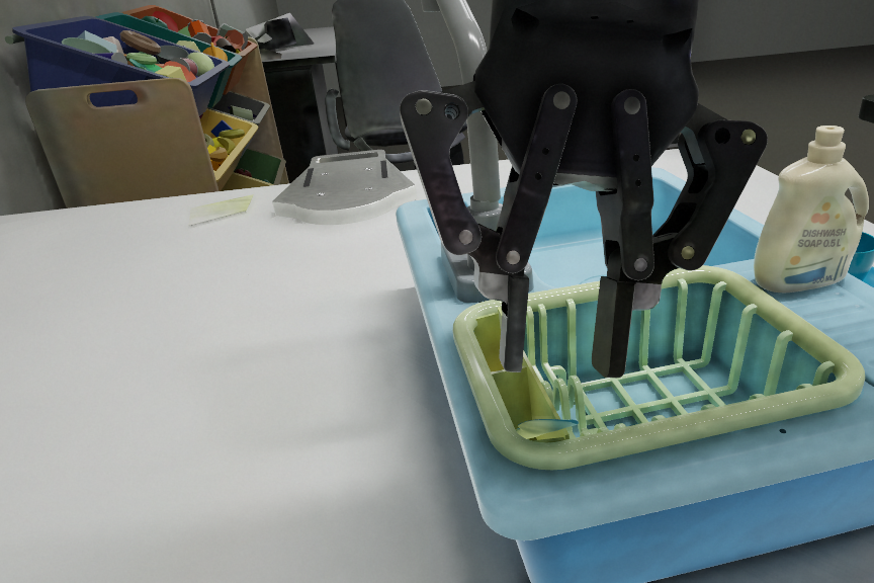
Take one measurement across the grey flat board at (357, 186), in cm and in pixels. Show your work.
Actual span ≈ 18.6 cm
Edge pixels: (278, 195), (410, 181)
Span in the image = √((410 - 278)² + (195 - 181)²) = 133 px
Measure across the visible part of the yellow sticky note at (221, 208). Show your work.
Actual span ≈ 8.6 cm
Edge pixels: (189, 217), (250, 201)
Span in the image = √((250 - 189)² + (217 - 201)²) = 63 px
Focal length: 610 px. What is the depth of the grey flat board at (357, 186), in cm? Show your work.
Distance = focal length · actual span / span in the image = 610 · 18.6 / 133 = 85.3 cm
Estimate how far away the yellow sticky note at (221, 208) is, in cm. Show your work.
Distance = focal length · actual span / span in the image = 610 · 8.6 / 63 = 83.3 cm
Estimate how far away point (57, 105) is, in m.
1.169
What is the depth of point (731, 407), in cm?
27.2
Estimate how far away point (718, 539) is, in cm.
30.5
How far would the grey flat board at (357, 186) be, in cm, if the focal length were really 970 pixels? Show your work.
Distance = focal length · actual span / span in the image = 970 · 18.6 / 133 = 135.7 cm
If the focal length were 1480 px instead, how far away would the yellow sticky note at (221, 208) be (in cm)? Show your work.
Distance = focal length · actual span / span in the image = 1480 · 8.6 / 63 = 202.0 cm
